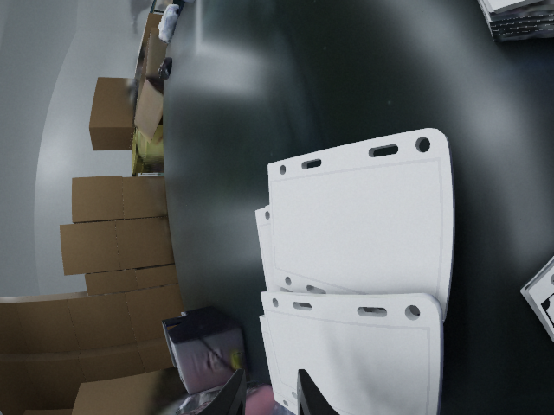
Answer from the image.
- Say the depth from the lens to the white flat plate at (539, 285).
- about 8.1 centimeters
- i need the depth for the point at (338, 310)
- about 12.8 centimeters
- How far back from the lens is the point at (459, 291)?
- about 14.2 centimeters
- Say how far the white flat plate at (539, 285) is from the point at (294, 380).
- about 19.3 centimeters
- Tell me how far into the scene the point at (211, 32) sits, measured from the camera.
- about 51.2 centimeters
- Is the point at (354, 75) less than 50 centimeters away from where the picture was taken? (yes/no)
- yes
